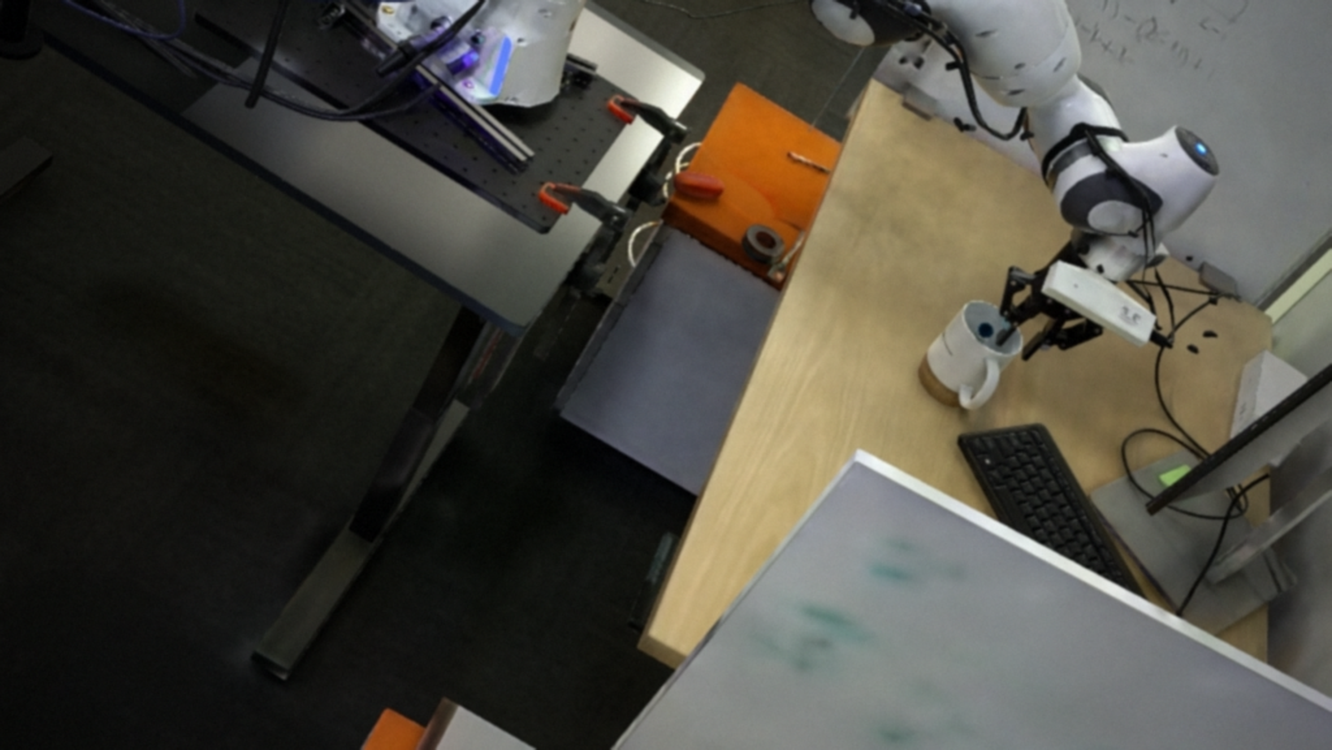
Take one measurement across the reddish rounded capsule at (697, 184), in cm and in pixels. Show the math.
Actual size ≈ 8.5 cm
Edge pixels: (672, 179), (724, 190)
Apparent size = √((724 - 672)² + (190 - 179)²) = 53 px
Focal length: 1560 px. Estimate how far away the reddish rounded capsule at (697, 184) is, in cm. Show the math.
Depth = focal length × actual size / apparent size = 1560 × 8.5 / 53 = 250.2 cm
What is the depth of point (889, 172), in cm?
225.3
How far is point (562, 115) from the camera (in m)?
1.858
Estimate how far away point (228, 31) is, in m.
1.703
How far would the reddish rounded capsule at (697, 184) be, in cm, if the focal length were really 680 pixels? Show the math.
Depth = focal length × actual size / apparent size = 680 × 8.5 / 53 = 109.1 cm
